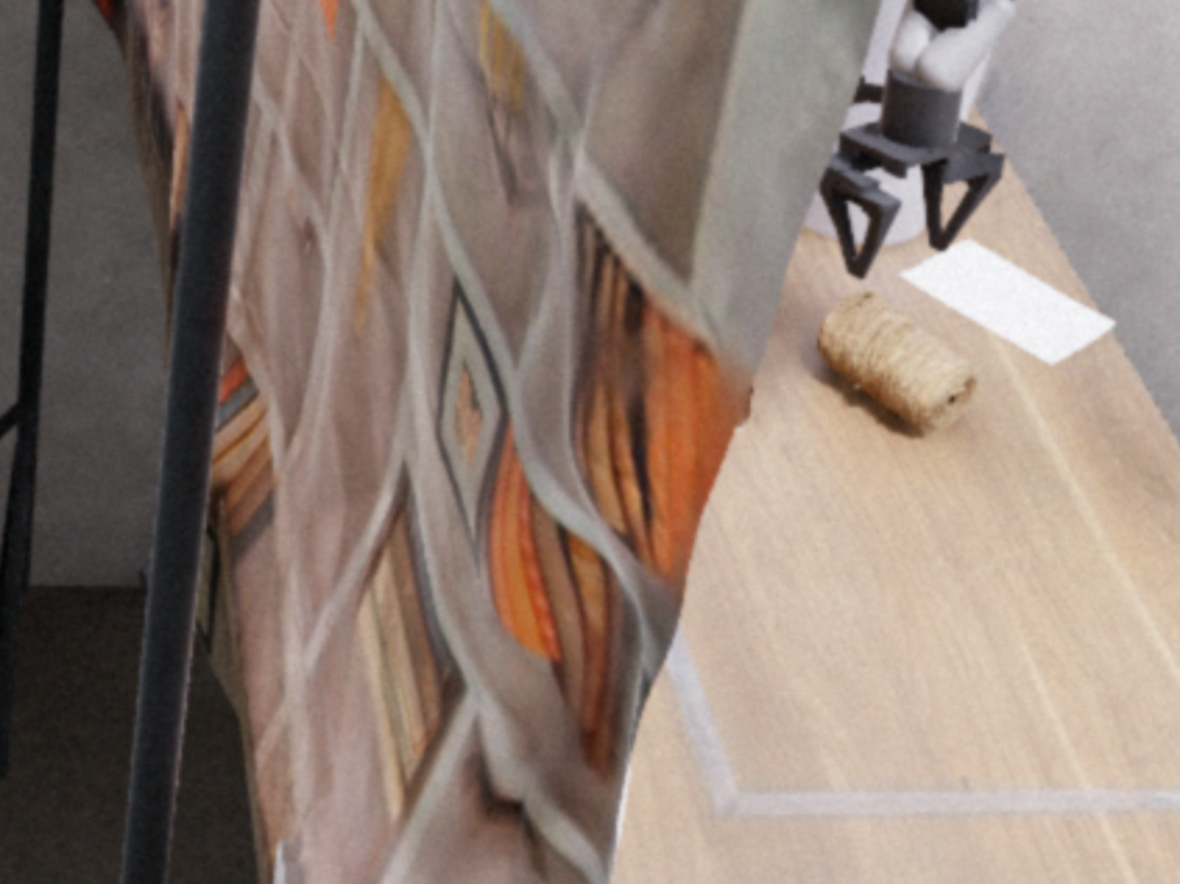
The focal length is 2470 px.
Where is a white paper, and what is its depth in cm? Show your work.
Pixel: (961, 274)
Opposite edges: (932, 257), (1087, 345)
Apparent span = √((1087 - 932)² + (345 - 257)²) = 178 px
Physical span ≈ 15.5 cm
Distance = focal length × physical span / apparent span = 2470 × 15.5 / 178 = 215.1 cm
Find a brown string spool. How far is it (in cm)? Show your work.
Pixel: (871, 336)
Opposite edges: (830, 312), (960, 412)
Apparent span = √((960 - 830)² + (412 - 312)²) = 164 px
Physical span ≈ 12.4 cm
Distance = focal length × physical span / apparent span = 2470 × 12.4 / 164 = 186.8 cm
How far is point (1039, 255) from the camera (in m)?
2.124
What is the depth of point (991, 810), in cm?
153.1
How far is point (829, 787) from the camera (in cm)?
151.4
